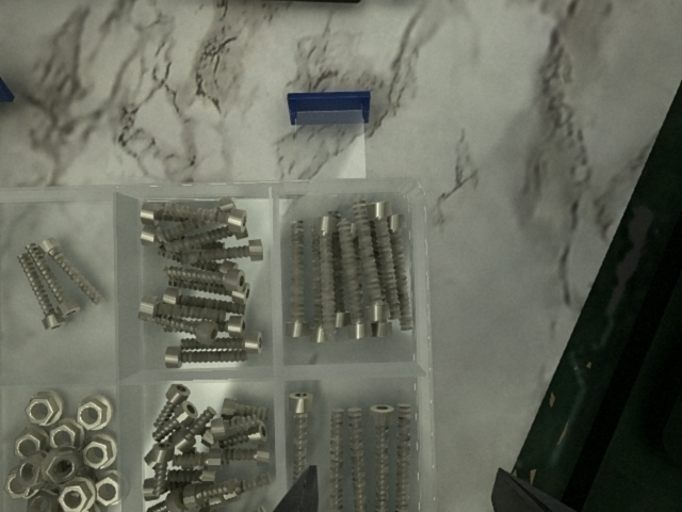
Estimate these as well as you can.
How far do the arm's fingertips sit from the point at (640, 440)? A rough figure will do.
12 cm
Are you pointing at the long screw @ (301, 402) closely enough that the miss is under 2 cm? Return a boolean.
false
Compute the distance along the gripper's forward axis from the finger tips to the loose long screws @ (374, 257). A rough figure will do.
7 cm
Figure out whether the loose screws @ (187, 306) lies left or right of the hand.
left
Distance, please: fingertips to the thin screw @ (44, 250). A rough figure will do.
14 cm
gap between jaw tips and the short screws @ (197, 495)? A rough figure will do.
8 cm
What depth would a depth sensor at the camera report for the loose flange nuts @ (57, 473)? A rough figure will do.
17 cm
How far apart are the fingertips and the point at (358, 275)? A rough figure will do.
7 cm
